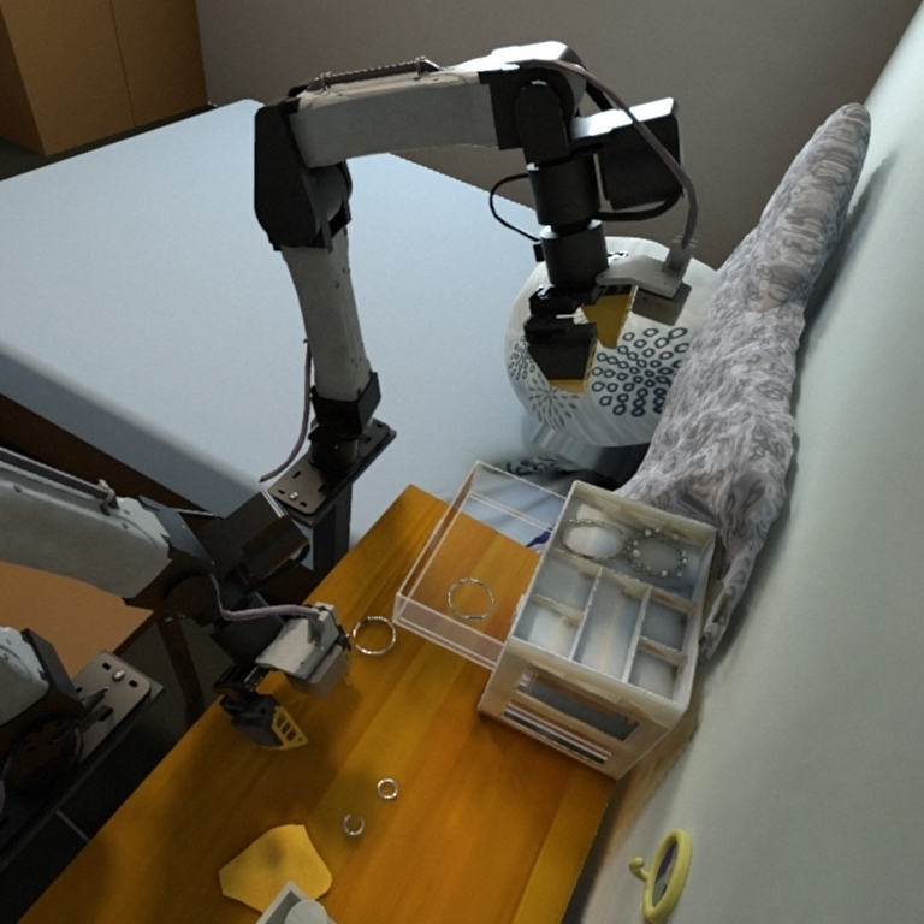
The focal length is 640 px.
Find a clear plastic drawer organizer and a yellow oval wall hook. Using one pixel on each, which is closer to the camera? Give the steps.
Clear plastic drawer organizer: pixel (611, 658), depth ≈ 61.1 cm
Yellow oval wall hook: pixel (661, 877), depth ≈ 44.8 cm
Compare the depths: 44.8 < 61.1
Closer: yellow oval wall hook
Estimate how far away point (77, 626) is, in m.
0.995
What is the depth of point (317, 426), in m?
0.795
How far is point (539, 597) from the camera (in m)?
0.634
